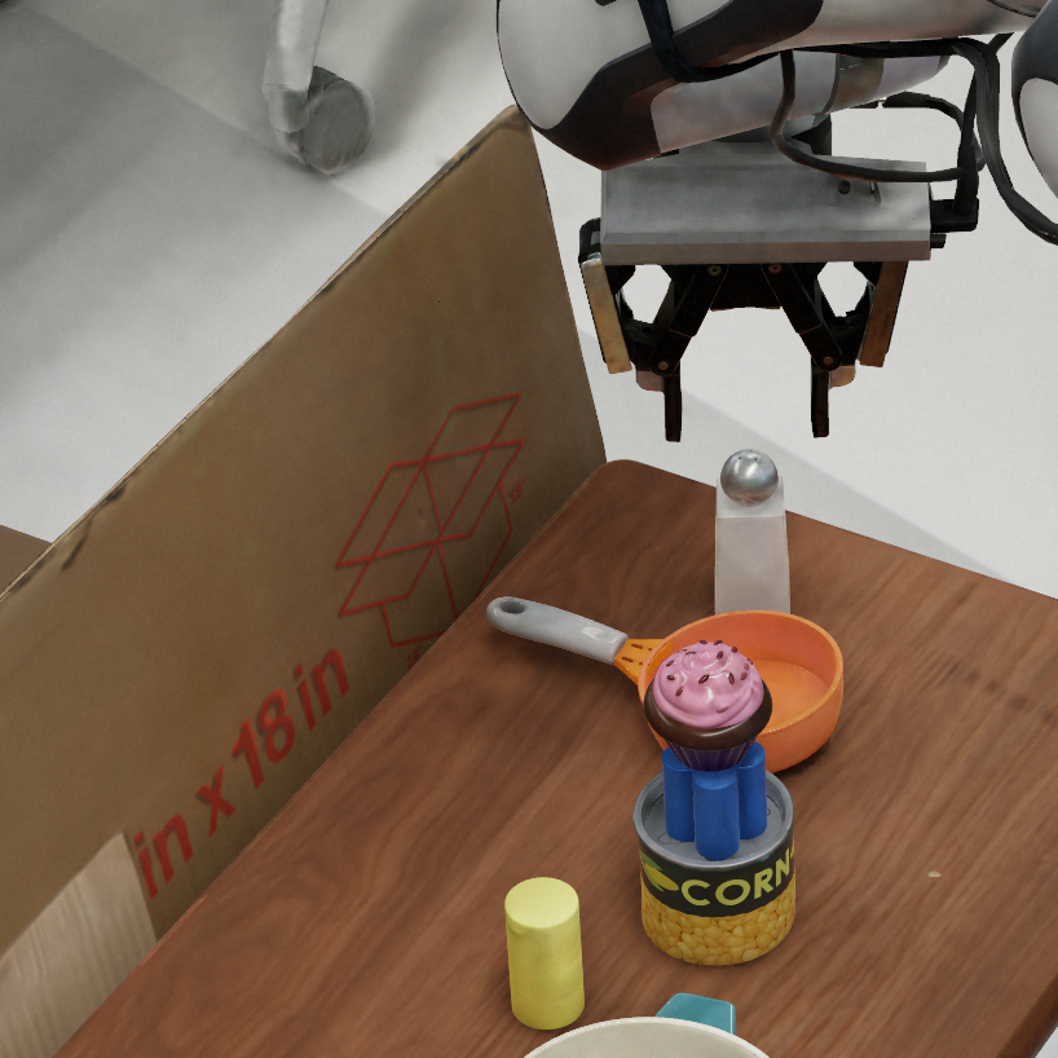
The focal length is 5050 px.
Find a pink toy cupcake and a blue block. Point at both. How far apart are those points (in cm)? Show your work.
Pink toy cupcake: pixel (692, 714), depth ~ 202.3 cm
Blue block: pixel (709, 819), depth ~ 205.4 cm
Difference across the image ~ 4.4 cm
Depth difference = 205.4 - 202.3 = 3.1 cm
Total distance = sqrt(difference across the image**2 + depth difference**2) = sqrt(4.4**2 + 3.1**2) = 5.4 cm
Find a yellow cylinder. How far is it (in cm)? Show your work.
Pixel: (559, 987)
Edge pixels: (540, 877), (549, 1029)
Size in the image = sqrt((549 - 540)**2 + (1029 - 877)**2) = 152 px
Real size ~ 6.5 cm
Depth = focal length * real size / size in the image = 5050 * 6.5 / 152 = 216.0 cm
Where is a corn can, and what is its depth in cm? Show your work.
Pixel: (713, 933)
Edge pixels: (641, 901), (795, 894)
Size in the image = sqrt((795 - 641)**2 + (901 - 894)**2) = 154 px
Real size ~ 6.4 cm
Depth = focal length * real size / size in the image = 5050 * 6.4 / 154 = 209.9 cm
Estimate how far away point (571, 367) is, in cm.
237.3
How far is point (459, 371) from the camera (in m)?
2.295
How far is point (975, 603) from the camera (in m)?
2.268
